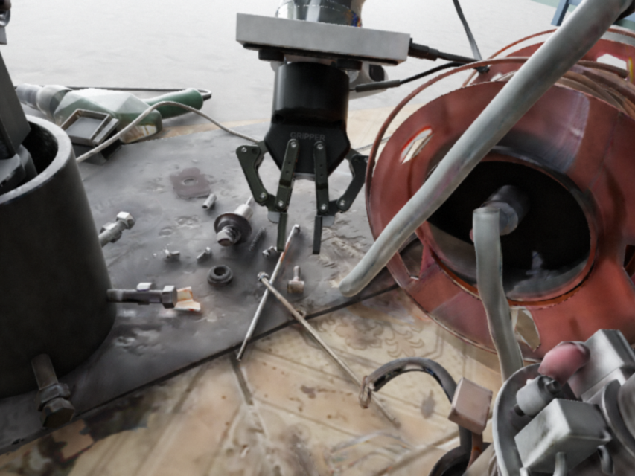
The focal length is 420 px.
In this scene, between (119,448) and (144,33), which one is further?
(144,33)

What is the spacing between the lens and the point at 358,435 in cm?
31.8

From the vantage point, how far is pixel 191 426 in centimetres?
31.2

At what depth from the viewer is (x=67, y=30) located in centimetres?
103.9

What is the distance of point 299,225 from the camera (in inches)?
19.62

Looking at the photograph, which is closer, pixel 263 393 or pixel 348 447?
pixel 348 447

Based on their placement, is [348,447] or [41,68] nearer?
[348,447]

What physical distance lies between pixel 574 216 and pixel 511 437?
0.209 metres

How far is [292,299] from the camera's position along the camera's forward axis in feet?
1.340

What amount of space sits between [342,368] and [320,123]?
22.6 centimetres

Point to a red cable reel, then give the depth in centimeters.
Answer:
(551, 145), 24.9 centimeters

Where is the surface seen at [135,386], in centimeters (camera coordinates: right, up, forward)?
(-14.0, -11.4, 32.6)

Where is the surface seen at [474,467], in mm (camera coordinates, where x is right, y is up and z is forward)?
(72, -106, 190)

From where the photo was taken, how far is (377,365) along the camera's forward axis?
36.8 cm

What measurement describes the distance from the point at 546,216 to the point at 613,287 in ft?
0.221

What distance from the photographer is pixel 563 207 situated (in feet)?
0.963

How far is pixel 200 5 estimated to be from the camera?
1.380m

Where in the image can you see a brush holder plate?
[549, 440]

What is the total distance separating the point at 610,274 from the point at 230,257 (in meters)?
0.334

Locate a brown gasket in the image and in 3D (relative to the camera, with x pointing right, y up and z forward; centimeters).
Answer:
(183,190), at (-16.7, 5.9, 52.6)
